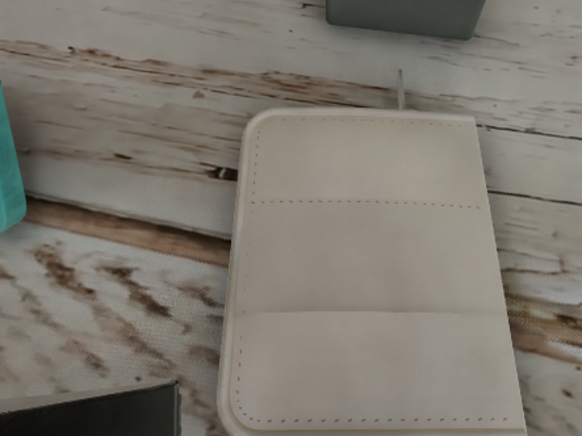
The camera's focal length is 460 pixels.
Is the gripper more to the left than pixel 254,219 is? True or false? false
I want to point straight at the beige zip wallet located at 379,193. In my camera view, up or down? up
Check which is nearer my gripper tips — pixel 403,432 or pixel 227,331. pixel 403,432
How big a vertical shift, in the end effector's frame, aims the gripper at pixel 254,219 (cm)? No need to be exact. up by 3
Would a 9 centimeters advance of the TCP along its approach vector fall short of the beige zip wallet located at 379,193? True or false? false
